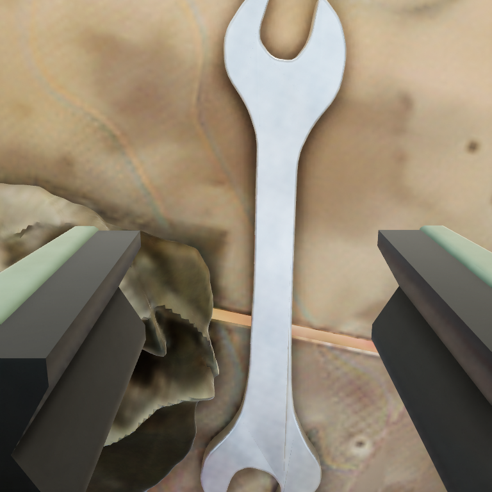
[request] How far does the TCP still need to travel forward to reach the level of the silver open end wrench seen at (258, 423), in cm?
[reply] roughly 5 cm
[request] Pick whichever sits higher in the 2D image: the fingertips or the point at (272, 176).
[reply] the point at (272, 176)
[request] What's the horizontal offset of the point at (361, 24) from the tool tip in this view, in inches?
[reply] 1 in right
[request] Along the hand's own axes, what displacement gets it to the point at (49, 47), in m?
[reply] 0.05 m left; 0.04 m up; 0.06 m forward
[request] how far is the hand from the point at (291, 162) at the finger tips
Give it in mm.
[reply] roughly 53 mm
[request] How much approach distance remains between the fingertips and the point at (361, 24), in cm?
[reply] roughly 6 cm
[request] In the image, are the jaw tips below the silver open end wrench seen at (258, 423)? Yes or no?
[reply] no
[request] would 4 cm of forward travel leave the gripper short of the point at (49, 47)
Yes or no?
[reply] yes
